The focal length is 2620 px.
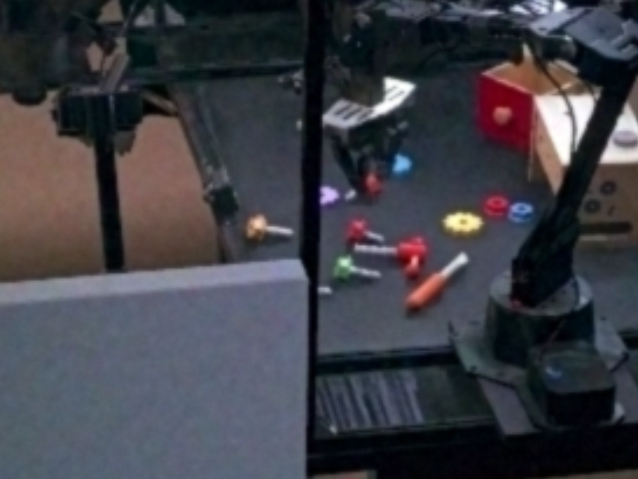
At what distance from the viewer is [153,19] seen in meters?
4.051

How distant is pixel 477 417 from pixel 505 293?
0.169m

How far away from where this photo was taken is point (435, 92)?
12.815 feet

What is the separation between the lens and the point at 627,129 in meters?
3.515

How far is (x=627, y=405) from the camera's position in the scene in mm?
3090

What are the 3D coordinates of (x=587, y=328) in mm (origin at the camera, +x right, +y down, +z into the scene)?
(324, 107, 3155)

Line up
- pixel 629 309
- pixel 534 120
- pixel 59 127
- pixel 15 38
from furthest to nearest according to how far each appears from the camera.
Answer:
1. pixel 15 38
2. pixel 534 120
3. pixel 629 309
4. pixel 59 127

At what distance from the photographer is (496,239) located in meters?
3.507

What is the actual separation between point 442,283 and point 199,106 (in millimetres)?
635

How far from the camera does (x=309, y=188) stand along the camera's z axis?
2874mm

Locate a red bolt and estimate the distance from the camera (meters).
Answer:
[417, 253], 3.427 meters

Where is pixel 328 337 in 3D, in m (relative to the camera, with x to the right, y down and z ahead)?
(0.012, 0.123, 3.274)

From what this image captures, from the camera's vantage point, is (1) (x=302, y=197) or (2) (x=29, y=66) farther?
(2) (x=29, y=66)

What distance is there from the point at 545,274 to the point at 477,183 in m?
0.537

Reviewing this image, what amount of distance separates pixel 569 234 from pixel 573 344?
0.431 ft

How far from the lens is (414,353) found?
320.7 centimetres

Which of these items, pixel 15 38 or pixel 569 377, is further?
pixel 15 38

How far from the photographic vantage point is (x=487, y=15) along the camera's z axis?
3.041 m
